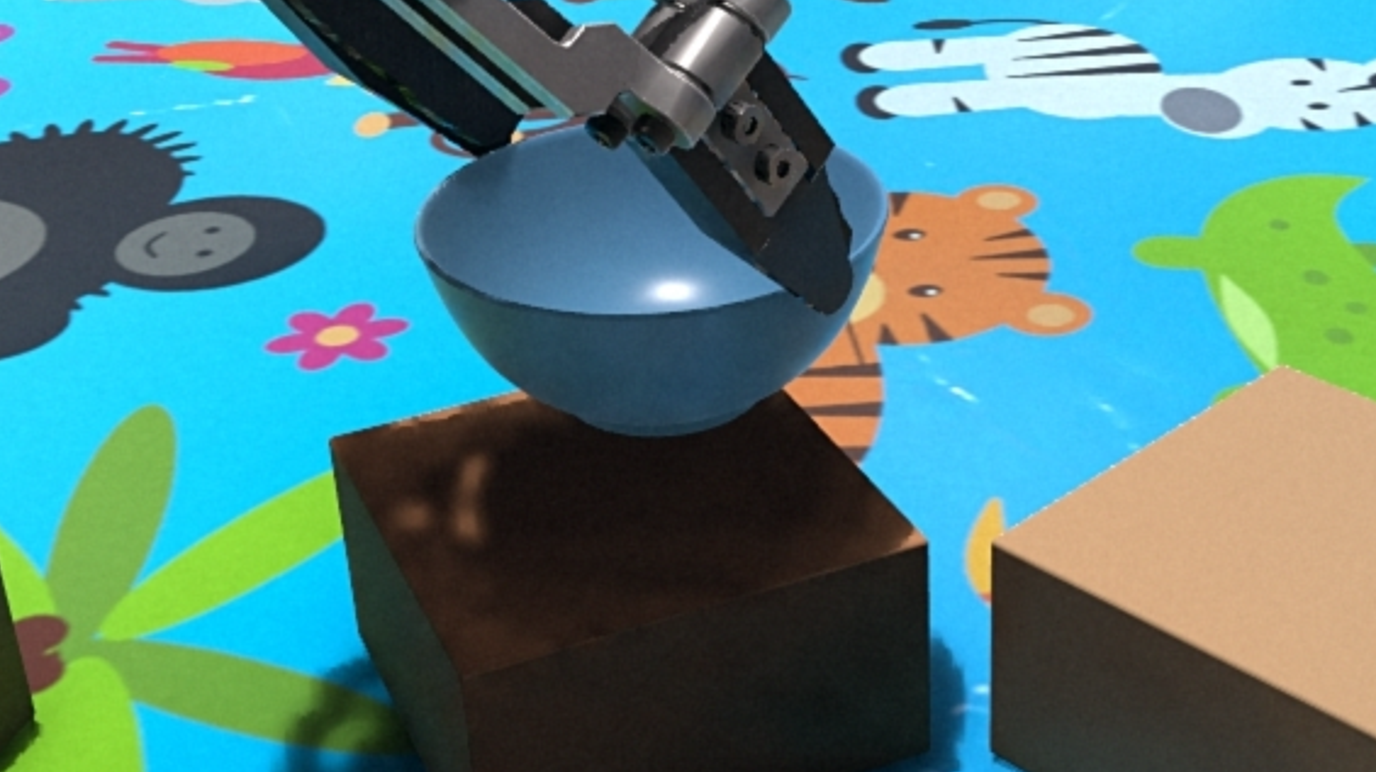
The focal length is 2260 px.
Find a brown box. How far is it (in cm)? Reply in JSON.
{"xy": [761, 612], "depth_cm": 36.8}
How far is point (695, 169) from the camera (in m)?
0.30
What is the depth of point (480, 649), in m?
0.35
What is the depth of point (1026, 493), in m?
0.47
